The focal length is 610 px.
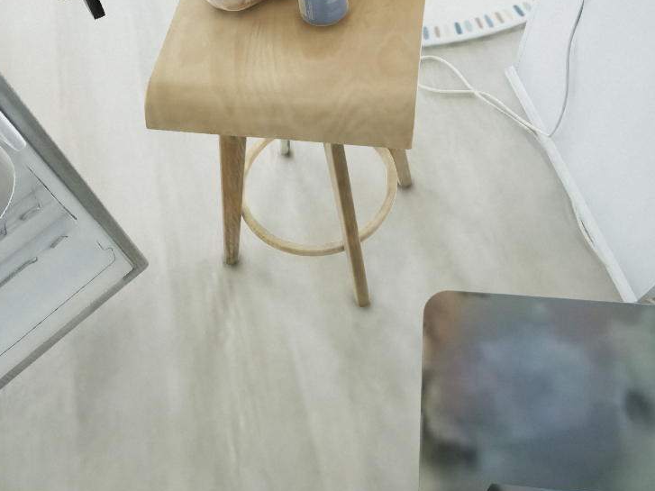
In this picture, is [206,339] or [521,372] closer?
[521,372]

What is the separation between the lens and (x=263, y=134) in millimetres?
778

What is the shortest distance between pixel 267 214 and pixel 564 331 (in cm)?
95.4

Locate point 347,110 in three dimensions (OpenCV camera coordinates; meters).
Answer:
(0.024, -0.167, 0.751)

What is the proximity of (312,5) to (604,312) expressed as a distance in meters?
0.527

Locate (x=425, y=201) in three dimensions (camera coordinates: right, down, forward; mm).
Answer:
(215, -98, 1364)

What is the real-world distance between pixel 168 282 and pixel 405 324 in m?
0.515

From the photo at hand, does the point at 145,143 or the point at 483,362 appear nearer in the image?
the point at 483,362

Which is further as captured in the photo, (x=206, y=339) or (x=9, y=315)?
(x=206, y=339)

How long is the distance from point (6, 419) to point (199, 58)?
2.845 feet

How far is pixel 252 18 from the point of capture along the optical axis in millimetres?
841

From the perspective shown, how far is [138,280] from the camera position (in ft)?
4.318

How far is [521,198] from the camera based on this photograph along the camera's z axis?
4.441 ft

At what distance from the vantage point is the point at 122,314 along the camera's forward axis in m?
1.283

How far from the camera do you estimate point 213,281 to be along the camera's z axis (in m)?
1.306

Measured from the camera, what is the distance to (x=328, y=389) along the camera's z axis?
1194mm

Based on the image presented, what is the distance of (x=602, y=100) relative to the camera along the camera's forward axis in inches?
45.78
